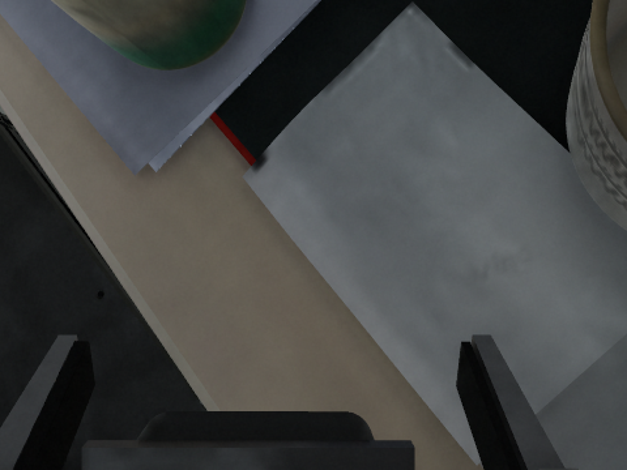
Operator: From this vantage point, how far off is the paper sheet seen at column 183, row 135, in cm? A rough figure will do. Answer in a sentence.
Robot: The paper sheet seen at column 183, row 135 has a depth from the camera of 27 centimetres.
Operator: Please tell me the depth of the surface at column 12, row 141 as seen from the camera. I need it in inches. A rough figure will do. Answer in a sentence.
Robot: Relative to the camera, the surface at column 12, row 141 sits at a depth of 29 inches.
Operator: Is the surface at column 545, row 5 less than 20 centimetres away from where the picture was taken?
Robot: No
